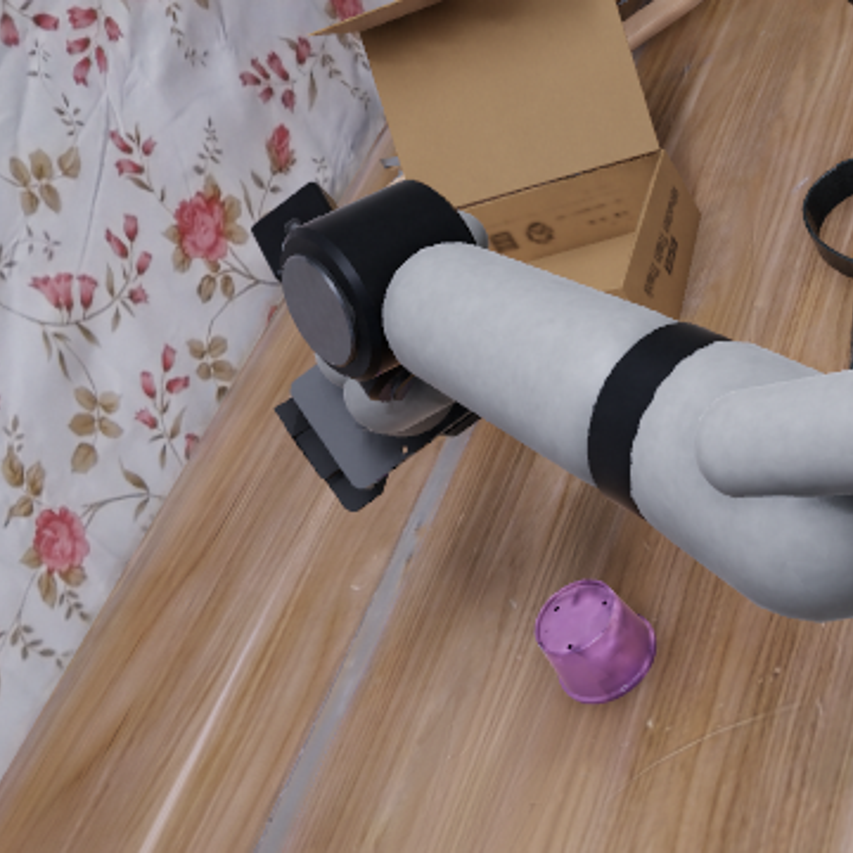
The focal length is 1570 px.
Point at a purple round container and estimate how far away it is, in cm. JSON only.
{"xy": [581, 643], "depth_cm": 83.5}
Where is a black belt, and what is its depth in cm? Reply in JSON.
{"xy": [813, 212], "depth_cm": 102.9}
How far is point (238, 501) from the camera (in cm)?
115.5
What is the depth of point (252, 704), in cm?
99.4
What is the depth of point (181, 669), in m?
1.054
